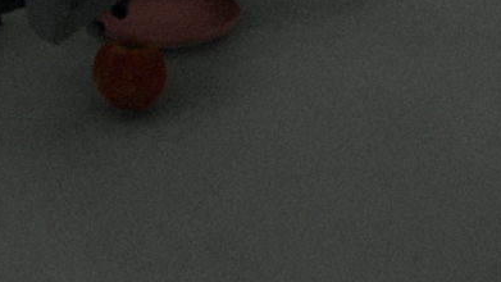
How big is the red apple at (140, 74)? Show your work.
Real span ≈ 7.4 cm
Endpoints: (92, 74), (167, 74)
Span in the image = 167 - 92 = 75 px
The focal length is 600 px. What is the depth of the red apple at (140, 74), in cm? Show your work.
Depth = focal length · real span / span in the image = 600 · 7.4 / 75 = 59.2 cm
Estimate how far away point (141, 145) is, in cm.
57.3
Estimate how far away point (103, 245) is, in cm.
45.4
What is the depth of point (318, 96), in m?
0.67
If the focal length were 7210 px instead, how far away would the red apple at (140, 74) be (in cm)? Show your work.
Depth = focal length · real span / span in the image = 7210 · 7.4 / 75 = 711.4 cm
